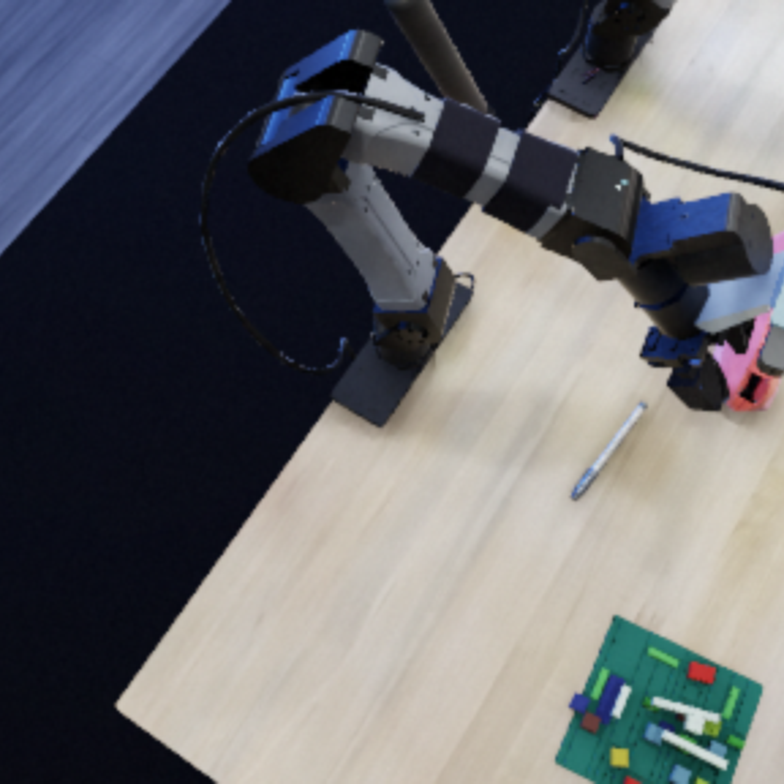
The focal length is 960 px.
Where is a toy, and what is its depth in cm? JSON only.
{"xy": [651, 692], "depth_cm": 95.5}
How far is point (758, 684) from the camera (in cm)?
95.6
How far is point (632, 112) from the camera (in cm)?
123.1
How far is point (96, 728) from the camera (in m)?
1.80
